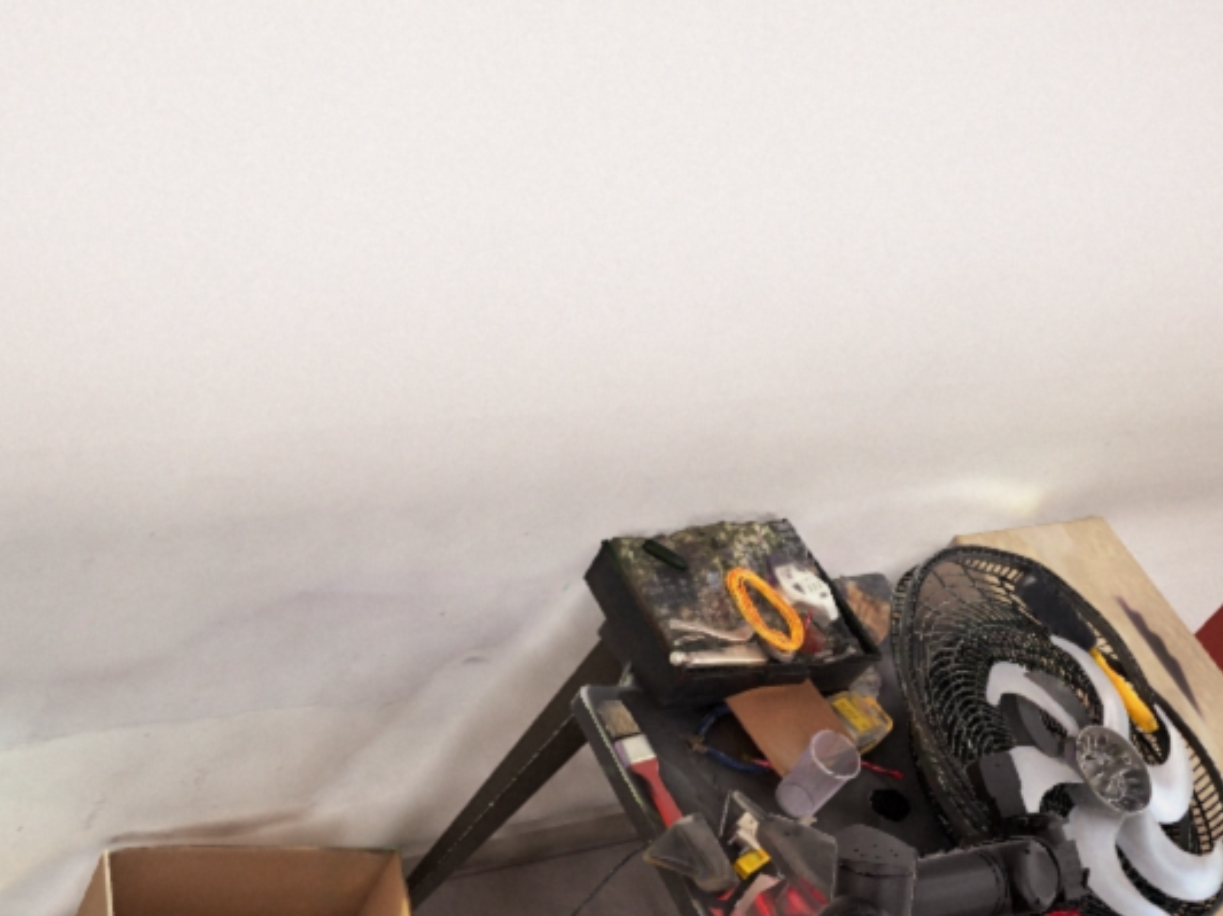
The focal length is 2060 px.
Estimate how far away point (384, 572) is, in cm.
238.6
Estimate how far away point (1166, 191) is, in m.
2.50
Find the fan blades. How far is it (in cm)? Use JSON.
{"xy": [1104, 806], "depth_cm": 255.8}
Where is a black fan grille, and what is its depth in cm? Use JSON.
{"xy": [1022, 733], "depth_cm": 258.6}
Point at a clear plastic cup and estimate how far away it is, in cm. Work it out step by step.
Location: (820, 779)
Edge pixels: (781, 807), (848, 740)
Size in pixels = sqrt((848 - 781)**2 + (807 - 740)**2) = 95 px
True size ~ 11.6 cm
Depth = focal length * true size / size in pixels = 2060 * 11.6 / 95 = 251.5 cm
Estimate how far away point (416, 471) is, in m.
2.25
